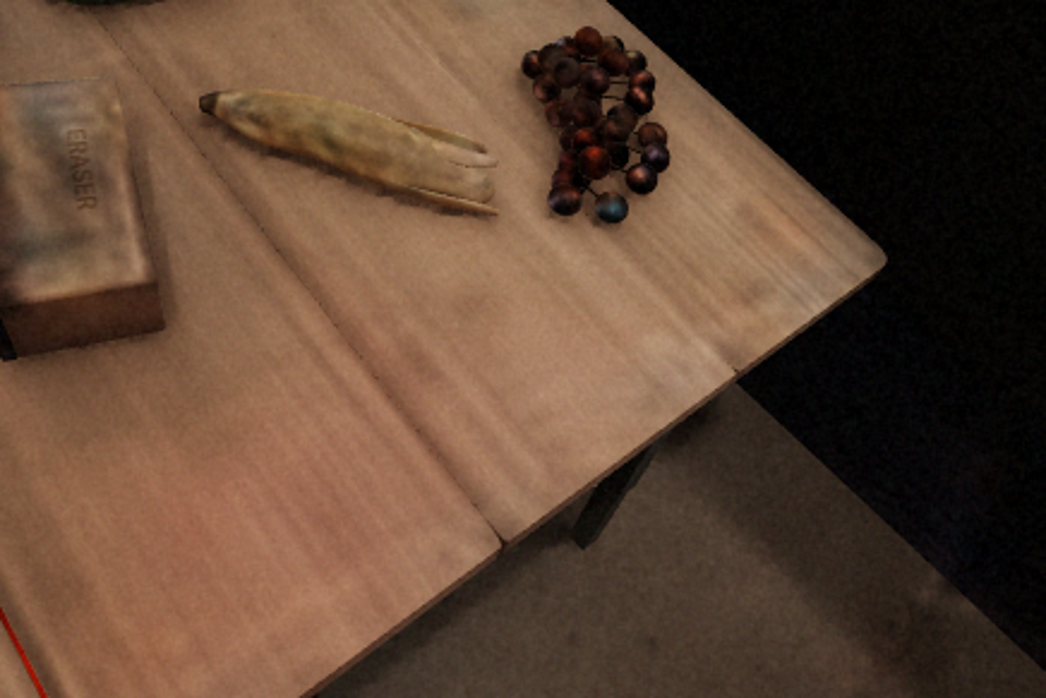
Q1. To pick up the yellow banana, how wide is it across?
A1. Looks like 32 millimeters.

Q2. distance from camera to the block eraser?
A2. It's about 336 millimeters away.

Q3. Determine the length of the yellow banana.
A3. Maybe 147 millimeters.

